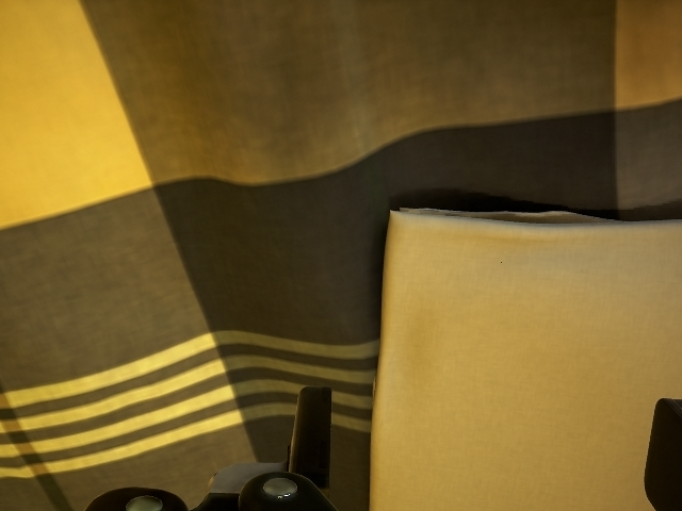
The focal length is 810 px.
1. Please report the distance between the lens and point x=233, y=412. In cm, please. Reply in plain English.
30.1cm from the camera.
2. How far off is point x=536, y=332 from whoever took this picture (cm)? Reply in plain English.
Approximately 24.8cm.
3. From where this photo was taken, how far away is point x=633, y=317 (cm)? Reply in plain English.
24.3cm, roughly.
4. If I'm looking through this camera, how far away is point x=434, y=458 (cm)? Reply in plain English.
Point x=434, y=458 sits about 27.4cm away.
